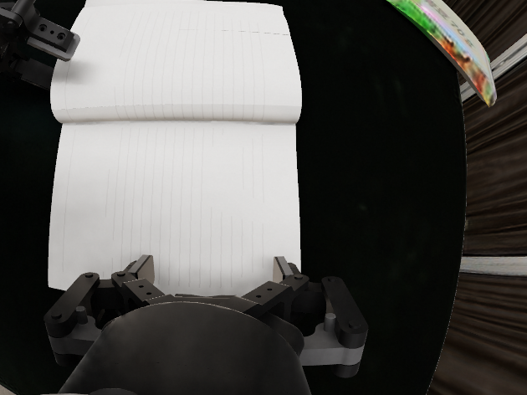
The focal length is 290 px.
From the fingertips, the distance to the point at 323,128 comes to 14.7 centimeters.
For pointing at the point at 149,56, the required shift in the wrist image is up.
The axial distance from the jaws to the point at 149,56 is 2.6 centimeters.
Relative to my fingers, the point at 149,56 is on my left.
